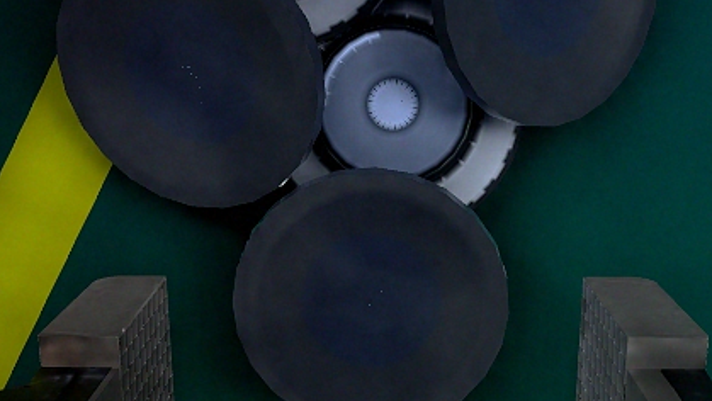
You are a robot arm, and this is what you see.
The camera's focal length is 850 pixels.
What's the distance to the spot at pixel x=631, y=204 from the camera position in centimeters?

13 cm.

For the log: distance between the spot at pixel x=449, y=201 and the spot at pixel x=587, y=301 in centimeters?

3 cm.

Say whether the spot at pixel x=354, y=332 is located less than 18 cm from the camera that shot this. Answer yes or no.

Yes.

